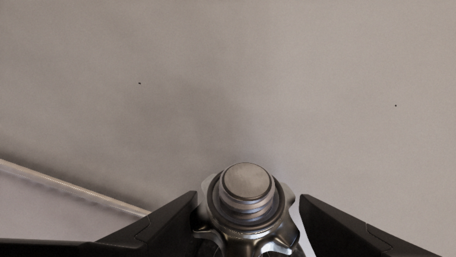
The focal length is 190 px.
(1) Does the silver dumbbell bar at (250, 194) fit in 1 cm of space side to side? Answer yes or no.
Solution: no
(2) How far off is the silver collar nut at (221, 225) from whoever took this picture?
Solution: 7.7 cm
